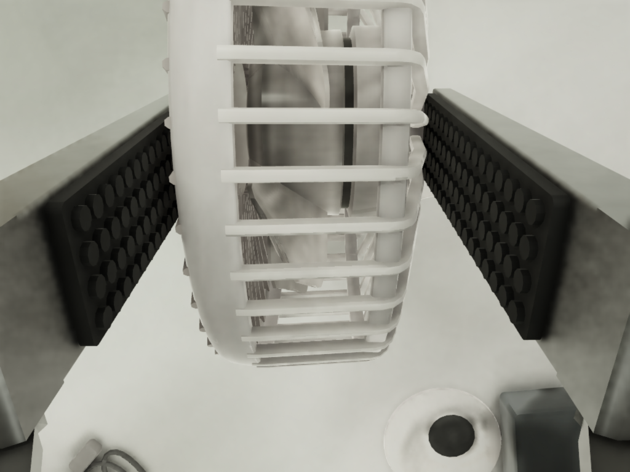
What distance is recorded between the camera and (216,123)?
3.11 inches

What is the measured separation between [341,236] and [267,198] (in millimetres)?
88

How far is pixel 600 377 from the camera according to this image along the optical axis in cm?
5.1

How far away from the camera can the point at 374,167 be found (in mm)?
82

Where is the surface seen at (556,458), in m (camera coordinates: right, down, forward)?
(0.139, 0.128, 0.290)

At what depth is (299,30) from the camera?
0.347 ft

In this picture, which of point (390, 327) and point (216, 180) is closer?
point (216, 180)

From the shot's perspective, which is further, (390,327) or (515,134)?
(390,327)

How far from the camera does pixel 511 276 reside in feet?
0.221

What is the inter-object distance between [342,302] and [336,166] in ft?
0.091

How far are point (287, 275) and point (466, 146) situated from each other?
0.038 meters

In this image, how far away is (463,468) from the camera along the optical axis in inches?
12.67

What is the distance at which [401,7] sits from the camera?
8.0 cm

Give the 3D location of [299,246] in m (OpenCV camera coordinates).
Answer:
(-0.004, 0.002, 0.115)

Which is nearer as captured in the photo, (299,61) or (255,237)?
(299,61)

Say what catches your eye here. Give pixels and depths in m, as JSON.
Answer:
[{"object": "thin adapter cord", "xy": [136, 464], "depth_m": 0.332}, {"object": "small white desk fan", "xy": [290, 122], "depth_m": 0.079}]

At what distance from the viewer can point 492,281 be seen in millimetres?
74
